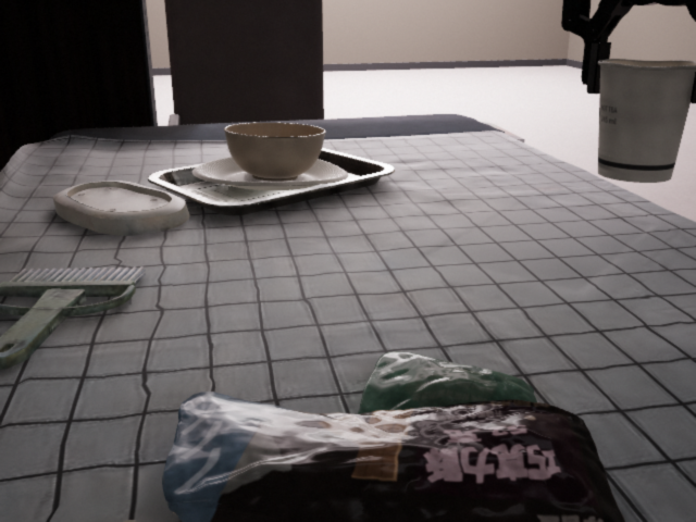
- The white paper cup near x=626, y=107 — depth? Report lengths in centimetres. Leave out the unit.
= 52.3
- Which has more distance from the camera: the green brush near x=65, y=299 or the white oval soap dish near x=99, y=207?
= white oval soap dish
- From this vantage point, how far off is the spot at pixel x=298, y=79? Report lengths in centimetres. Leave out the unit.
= 202.2
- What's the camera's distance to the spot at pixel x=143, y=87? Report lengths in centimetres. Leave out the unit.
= 131.5
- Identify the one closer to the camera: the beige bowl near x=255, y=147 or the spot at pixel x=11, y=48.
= beige bowl near x=255, y=147
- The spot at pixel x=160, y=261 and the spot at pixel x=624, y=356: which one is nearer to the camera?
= spot at pixel x=624, y=356
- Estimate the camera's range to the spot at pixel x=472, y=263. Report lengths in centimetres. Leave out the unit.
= 63.1
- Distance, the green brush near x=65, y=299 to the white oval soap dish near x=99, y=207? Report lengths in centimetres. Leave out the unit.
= 22.6
